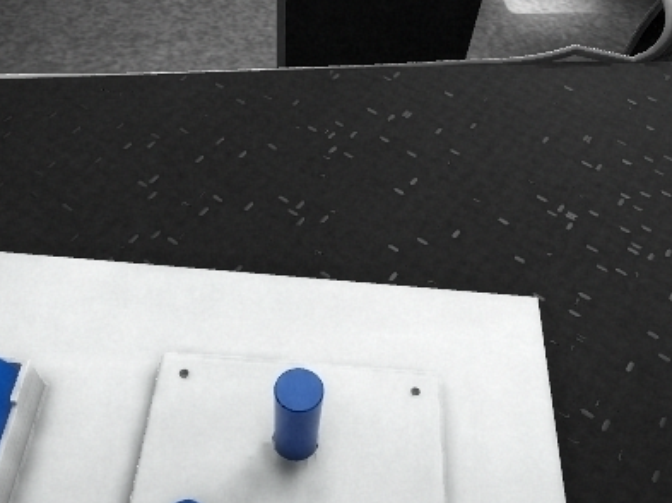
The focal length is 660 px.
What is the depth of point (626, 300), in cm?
30.5
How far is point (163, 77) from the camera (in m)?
0.36
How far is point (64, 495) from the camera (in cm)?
23.5
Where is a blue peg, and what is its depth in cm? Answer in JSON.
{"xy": [300, 416], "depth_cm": 20.8}
